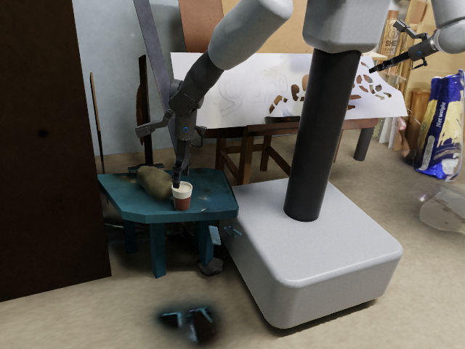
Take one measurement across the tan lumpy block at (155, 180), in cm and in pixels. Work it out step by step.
True size ≈ 8.3 cm
Opposite edges: (146, 190), (164, 172)
Size in pixels = √((164 − 146)² + (190 − 172)²) = 25 px
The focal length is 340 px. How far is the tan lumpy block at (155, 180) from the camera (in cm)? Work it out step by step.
Depth = focal length × true size ÷ size in pixels = 340 × 8.3 ÷ 25 = 112.9 cm
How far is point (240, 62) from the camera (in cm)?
71.2
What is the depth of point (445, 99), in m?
1.924
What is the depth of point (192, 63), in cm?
130.2
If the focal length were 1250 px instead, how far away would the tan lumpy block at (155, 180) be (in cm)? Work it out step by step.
Depth = focal length × true size ÷ size in pixels = 1250 × 8.3 ÷ 25 = 415.0 cm
